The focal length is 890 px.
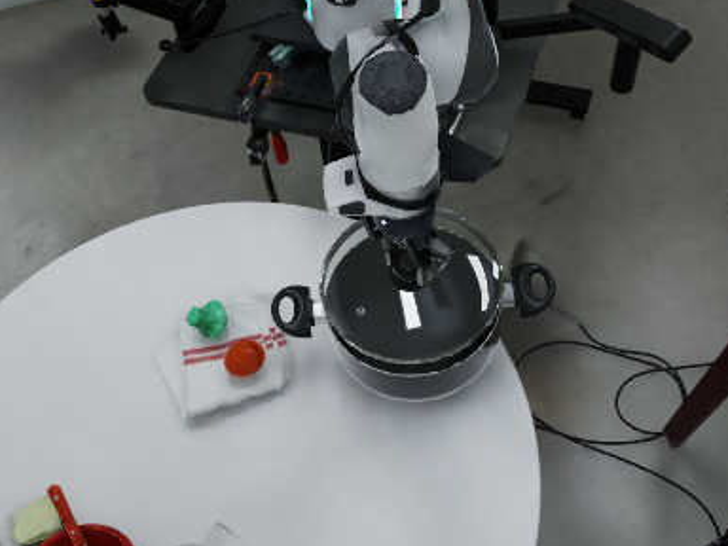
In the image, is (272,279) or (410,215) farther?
(272,279)

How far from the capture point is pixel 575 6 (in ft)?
3.601

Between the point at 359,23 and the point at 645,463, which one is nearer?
the point at 359,23

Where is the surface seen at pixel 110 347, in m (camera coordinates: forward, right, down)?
(1.336, -0.381, 0.112)

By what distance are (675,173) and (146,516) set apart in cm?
169.9

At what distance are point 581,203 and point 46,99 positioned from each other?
5.345 ft

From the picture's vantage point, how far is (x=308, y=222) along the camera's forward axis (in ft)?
4.684

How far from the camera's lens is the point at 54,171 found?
255.1cm

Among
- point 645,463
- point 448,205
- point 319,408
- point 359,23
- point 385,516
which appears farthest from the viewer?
point 448,205

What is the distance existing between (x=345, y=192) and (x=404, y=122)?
0.466ft

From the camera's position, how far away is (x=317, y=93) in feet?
4.562

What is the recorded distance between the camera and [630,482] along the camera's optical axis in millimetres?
1902

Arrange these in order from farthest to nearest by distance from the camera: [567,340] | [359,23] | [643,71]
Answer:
[643,71] > [567,340] > [359,23]

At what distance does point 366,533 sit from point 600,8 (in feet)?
2.354

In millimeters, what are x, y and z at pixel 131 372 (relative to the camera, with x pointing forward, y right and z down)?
(1309, -342, 146)

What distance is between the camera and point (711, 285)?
2142 mm

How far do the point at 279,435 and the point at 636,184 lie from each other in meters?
1.446

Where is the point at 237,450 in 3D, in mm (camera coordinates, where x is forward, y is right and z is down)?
(1226, -174, 244)

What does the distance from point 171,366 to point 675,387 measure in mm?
1218

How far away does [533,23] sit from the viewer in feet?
4.418

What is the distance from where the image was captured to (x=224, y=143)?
254.7 cm

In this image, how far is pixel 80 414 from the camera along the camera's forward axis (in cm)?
128.0

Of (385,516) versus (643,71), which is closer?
(385,516)
